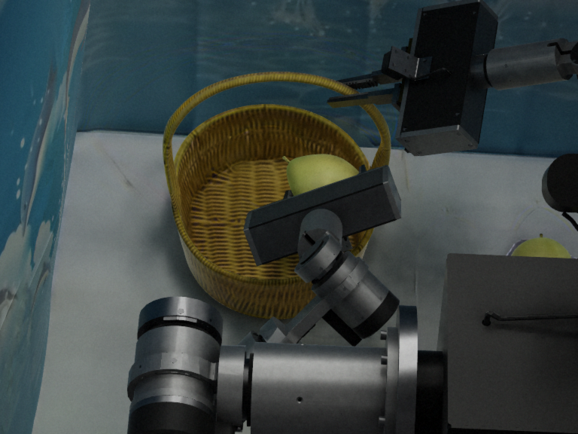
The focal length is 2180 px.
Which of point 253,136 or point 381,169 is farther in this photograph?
point 253,136

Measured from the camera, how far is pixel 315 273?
2127 millimetres

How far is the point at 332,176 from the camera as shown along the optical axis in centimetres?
241.5

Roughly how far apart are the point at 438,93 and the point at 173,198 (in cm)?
36.7

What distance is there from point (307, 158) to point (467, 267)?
61.5 cm

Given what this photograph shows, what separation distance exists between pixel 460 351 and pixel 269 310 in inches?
28.18

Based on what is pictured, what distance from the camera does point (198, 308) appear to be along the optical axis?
188.4 cm

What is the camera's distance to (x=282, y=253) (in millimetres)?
2289

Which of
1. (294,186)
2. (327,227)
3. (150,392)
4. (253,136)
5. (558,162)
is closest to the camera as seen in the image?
(558,162)

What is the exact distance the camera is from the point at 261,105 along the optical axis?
8.548 feet

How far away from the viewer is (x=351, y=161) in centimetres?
258.2

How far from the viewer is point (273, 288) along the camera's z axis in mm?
2446

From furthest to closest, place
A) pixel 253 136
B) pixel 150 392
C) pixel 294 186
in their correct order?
pixel 253 136 → pixel 294 186 → pixel 150 392

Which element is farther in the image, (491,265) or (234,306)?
(234,306)

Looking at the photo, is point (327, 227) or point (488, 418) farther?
point (327, 227)

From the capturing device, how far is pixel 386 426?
1.82m

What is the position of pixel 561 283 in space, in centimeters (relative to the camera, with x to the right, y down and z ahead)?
(23.0, 5.6, 184.1)

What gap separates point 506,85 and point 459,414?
597 millimetres

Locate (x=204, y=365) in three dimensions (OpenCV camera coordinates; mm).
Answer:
(-72, 126, 1851)

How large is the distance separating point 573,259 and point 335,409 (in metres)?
0.24

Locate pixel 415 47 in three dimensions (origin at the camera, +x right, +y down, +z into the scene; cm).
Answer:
(13.5, -18.0, 233.1)

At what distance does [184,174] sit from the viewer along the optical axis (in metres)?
2.58

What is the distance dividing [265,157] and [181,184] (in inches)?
5.43
